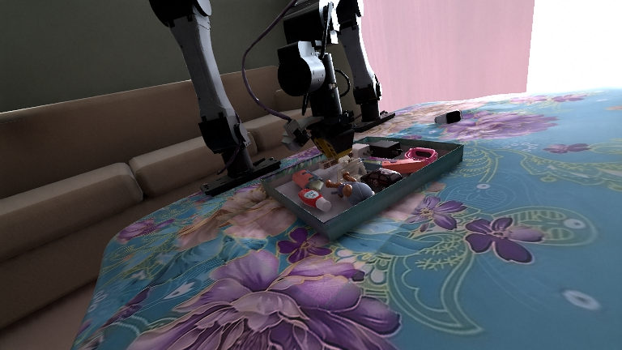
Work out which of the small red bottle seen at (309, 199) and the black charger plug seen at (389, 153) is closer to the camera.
the small red bottle
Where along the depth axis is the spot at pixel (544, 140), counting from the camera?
15.4 inches
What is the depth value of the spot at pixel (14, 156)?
49.0 inches
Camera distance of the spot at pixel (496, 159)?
14.8 inches
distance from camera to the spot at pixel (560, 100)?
22.5 inches
